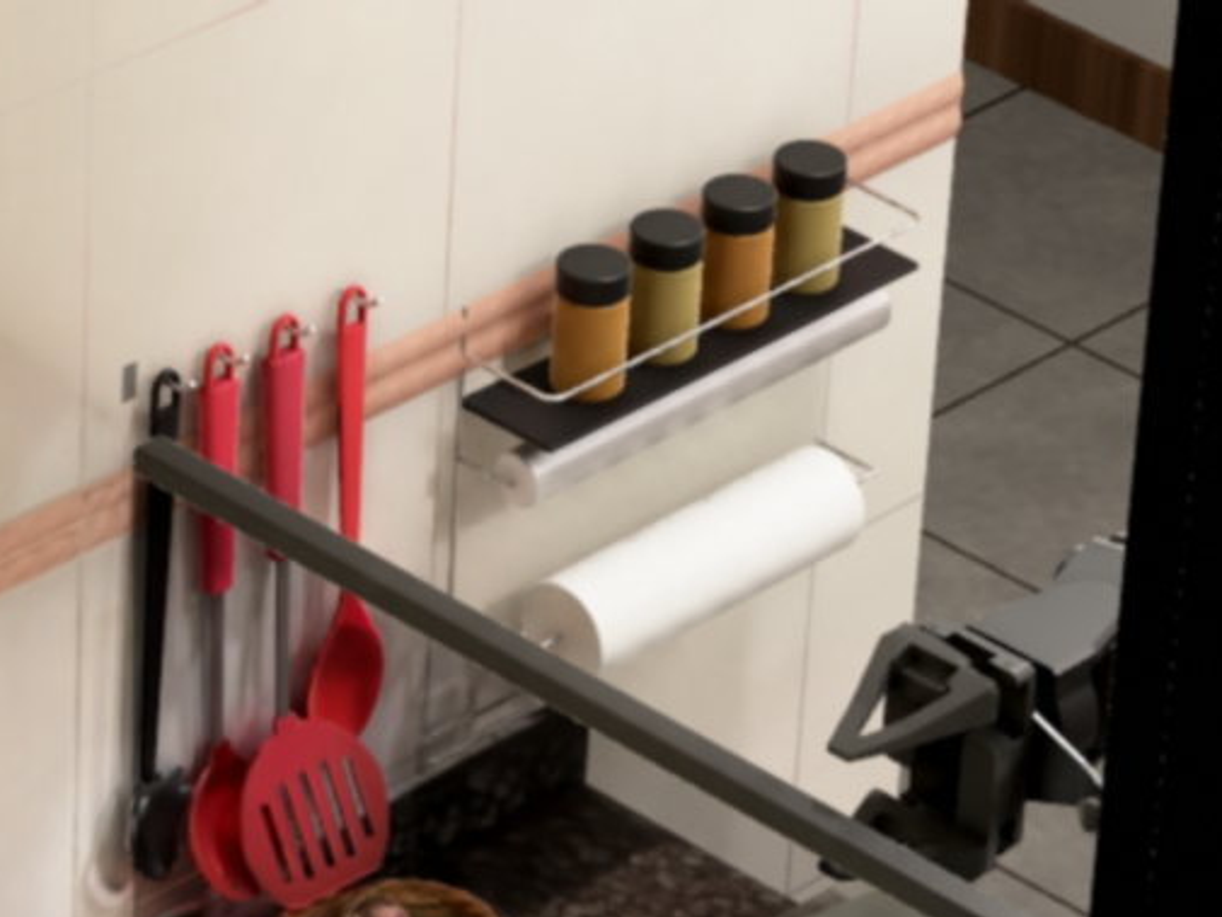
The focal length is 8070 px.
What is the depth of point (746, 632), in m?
4.815
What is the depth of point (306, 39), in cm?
427.8
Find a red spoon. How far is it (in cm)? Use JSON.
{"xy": [356, 383], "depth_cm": 441.1}
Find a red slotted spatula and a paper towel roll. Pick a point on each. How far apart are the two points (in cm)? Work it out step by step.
Red slotted spatula: pixel (281, 398), depth ≈ 436.7 cm
Paper towel roll: pixel (782, 538), depth ≈ 466.2 cm
Offset in the image plane ≈ 28.6 cm
Depth offset = 466.2 − 436.7 = 29.5 cm
Straight-line distance = √(offset in the image plane² + depth offset²) = √(28.6² + 29.5²) = 41.1 cm
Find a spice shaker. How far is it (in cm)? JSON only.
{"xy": [596, 301], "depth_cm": 447.5}
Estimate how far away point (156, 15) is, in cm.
418.0
